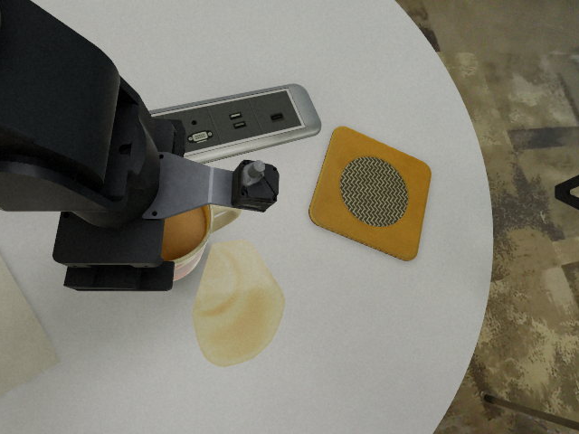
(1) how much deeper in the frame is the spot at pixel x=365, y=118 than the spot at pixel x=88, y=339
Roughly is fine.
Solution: 18 cm.
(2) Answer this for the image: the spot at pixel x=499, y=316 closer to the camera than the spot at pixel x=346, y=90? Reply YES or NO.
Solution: NO.
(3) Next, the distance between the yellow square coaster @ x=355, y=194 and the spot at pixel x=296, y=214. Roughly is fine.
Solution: 9 cm.
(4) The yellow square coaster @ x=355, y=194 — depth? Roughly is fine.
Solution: 50 cm.
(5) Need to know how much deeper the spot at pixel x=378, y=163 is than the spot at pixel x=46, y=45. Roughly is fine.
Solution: 37 cm.
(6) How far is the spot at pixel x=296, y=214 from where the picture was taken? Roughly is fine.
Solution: 47 cm.
